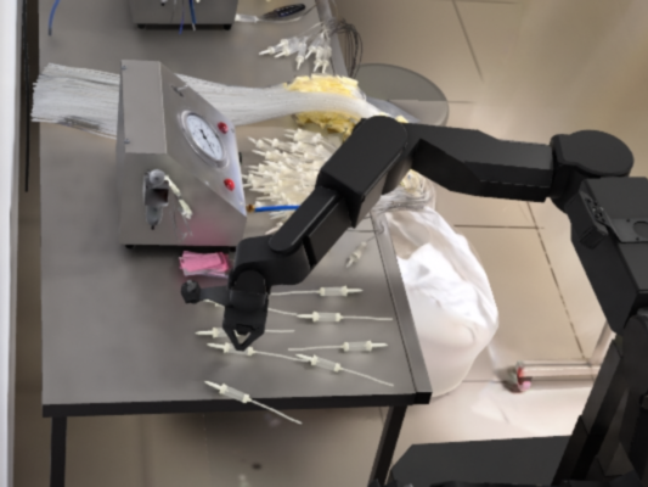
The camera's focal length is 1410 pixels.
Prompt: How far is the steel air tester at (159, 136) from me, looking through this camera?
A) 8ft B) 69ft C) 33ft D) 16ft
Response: A)

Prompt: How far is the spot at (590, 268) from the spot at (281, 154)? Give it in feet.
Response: 2ft

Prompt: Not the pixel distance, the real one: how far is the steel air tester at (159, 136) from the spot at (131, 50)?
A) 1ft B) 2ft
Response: B)

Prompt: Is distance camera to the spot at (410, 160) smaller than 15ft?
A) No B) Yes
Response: B)

